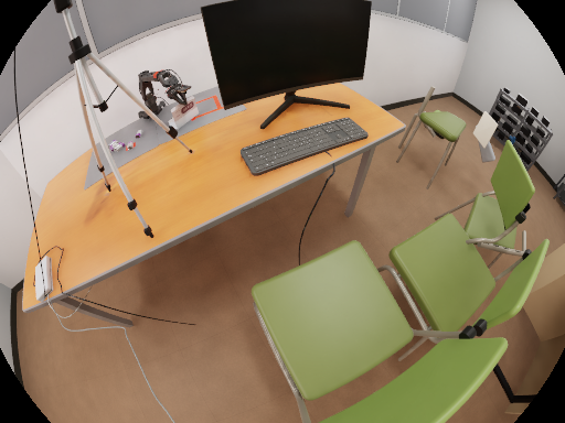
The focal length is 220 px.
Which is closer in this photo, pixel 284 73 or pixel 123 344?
pixel 284 73

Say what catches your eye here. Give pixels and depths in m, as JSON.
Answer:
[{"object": "white open box", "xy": [184, 111], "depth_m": 0.773}, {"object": "keyboard", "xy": [302, 143], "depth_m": 0.649}, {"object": "monitor", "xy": [328, 46], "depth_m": 0.603}, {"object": "hub", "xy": [46, 274], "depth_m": 0.387}]

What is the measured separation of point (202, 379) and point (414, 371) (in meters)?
1.004

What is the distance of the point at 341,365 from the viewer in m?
0.536

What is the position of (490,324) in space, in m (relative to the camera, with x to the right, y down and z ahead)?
(0.566, 0.308, 0.332)

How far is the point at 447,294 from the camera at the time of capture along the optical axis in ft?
2.041

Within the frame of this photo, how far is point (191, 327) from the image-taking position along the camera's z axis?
3.294 ft

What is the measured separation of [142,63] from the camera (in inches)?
31.82

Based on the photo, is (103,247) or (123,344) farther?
(123,344)

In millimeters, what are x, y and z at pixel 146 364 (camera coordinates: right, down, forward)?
(-788, 883, 851)

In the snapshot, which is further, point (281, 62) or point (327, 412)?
point (327, 412)

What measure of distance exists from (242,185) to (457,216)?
168.5 centimetres

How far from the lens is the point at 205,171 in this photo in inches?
24.60

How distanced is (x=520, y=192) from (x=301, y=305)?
97.9 centimetres

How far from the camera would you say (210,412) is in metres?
0.724

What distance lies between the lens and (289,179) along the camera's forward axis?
58.9 cm

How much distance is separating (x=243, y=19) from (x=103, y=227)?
2.493 feet

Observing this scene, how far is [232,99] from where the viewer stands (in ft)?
2.104
